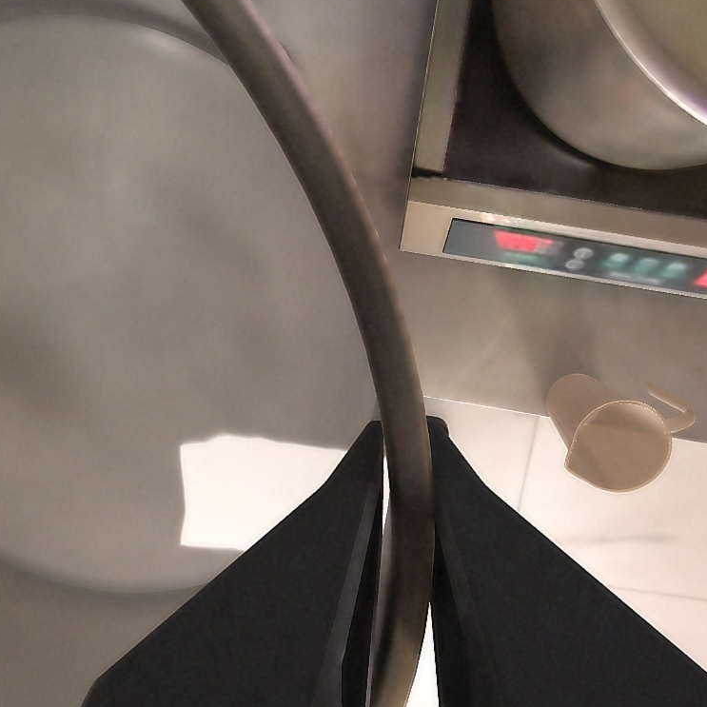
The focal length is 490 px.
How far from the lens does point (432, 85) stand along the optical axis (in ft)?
1.289

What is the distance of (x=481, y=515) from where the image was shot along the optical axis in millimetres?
69

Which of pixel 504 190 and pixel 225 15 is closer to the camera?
pixel 225 15

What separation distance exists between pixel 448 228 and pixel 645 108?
203mm

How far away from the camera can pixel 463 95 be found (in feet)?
1.287

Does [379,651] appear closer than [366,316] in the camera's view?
No

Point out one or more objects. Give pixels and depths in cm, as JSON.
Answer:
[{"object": "beige plastic measuring jug", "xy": [584, 416], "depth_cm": 44.8}]

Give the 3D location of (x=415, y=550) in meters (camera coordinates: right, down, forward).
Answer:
(0.011, 0.033, 0.085)

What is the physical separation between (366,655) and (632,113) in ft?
1.010

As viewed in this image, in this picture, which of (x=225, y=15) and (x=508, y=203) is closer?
(x=225, y=15)

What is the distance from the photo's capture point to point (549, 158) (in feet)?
1.305

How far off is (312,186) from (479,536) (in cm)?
5.3

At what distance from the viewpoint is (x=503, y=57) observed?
1.223 feet

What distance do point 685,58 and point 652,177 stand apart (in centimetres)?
24.5

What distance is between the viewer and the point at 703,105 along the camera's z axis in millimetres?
185

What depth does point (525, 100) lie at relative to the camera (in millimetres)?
379

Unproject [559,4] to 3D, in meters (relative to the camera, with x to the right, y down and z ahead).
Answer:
(0.109, -0.185, 0.244)

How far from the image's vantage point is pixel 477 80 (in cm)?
38.8
